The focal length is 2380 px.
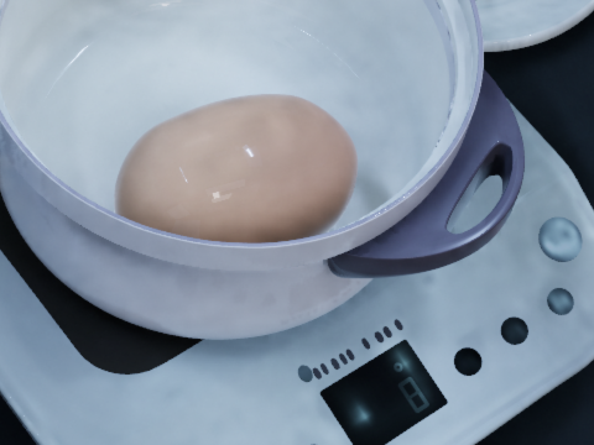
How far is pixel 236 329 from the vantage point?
0.549 meters

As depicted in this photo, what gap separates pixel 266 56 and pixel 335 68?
0.059 feet

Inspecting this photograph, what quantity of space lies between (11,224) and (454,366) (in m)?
0.113

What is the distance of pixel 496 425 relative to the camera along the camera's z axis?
0.576 meters

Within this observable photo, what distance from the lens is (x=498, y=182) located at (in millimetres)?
598

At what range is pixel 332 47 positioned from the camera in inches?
23.97

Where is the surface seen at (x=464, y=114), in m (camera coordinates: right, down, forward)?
(0.038, -0.025, 0.545)

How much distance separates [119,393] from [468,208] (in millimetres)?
102

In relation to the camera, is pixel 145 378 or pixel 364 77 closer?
pixel 145 378

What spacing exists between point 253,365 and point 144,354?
1.02 inches

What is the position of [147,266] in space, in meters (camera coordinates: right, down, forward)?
(-0.033, 0.010, 0.530)

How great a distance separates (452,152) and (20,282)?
11.2 centimetres

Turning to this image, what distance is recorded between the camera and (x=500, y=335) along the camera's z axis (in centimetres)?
58.3

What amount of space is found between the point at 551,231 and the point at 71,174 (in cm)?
12.0

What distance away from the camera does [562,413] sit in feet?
1.979

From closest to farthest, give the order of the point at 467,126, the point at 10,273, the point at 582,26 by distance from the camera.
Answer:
1. the point at 467,126
2. the point at 10,273
3. the point at 582,26

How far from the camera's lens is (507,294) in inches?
23.10

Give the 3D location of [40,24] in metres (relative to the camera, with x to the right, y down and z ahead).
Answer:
(-0.063, -0.049, 0.588)

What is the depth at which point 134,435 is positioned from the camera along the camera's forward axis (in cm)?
55.1

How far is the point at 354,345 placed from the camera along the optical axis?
0.572 metres

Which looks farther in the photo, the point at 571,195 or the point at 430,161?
the point at 571,195

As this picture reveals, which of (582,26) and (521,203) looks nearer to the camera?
(521,203)

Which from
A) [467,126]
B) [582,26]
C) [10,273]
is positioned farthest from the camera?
[582,26]
